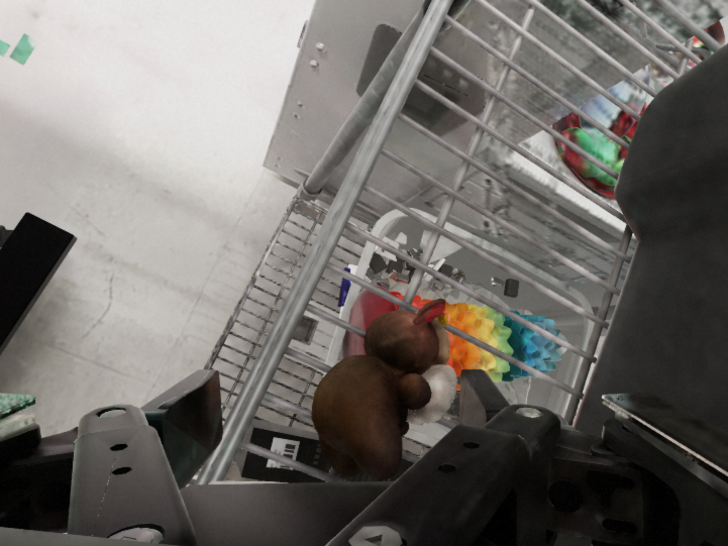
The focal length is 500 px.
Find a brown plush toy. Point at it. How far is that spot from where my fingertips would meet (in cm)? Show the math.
Where the fingertips would meet: pixel (341, 395), depth ~ 15.3 cm
Brown plush toy: pixel (378, 403), depth ~ 16.8 cm
Ahead = object depth - fingertip depth = 16.8 - 15.3 = 1.5 cm
Right of the fingertips ~ 1.1 cm
Down from the fingertips ~ 0.6 cm
Straight-line distance = sqrt(ahead**2 + right**2 + down**2) = sqrt(1.5**2 + 1.1**2 + 0.6**2) = 2.0 cm
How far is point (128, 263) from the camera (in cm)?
84.8
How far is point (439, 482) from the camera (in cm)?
6.2
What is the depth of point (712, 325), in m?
0.193
